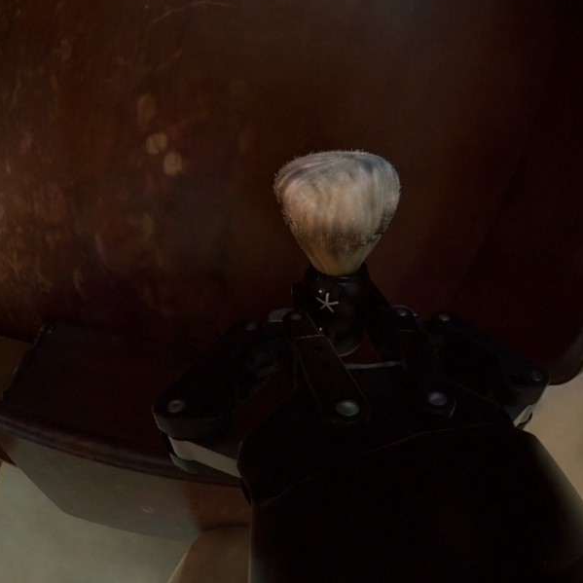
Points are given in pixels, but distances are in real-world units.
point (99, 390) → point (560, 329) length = 31.4 cm
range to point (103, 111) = 14.9 cm
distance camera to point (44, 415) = 16.0 cm
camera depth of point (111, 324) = 24.1 cm
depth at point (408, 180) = 19.3 cm
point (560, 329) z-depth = 14.2 cm
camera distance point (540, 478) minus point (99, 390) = -16.4 cm
